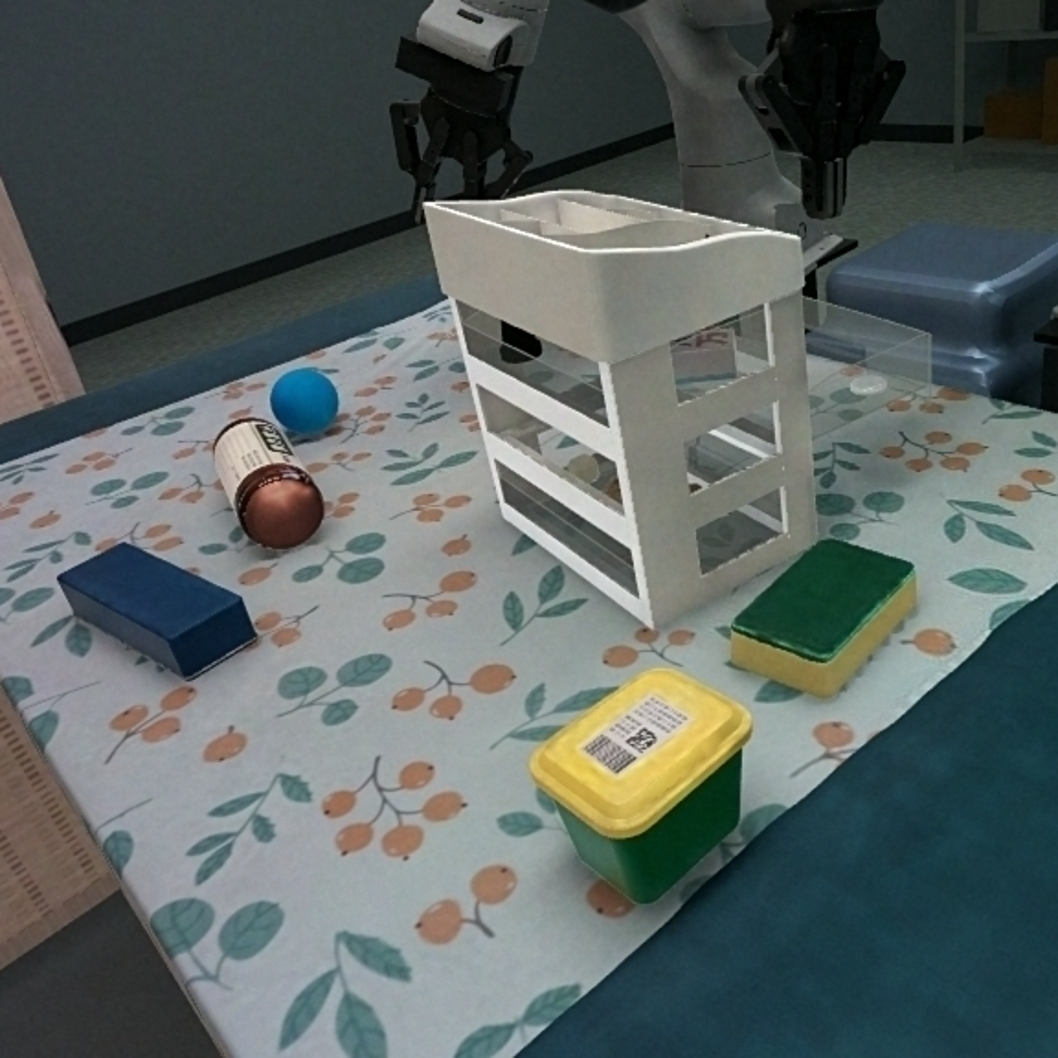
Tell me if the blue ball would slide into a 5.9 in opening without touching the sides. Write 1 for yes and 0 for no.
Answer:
1
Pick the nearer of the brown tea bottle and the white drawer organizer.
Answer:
The white drawer organizer.
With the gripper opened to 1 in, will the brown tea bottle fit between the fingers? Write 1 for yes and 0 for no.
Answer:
0
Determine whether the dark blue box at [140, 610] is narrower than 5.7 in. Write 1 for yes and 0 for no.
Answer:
1
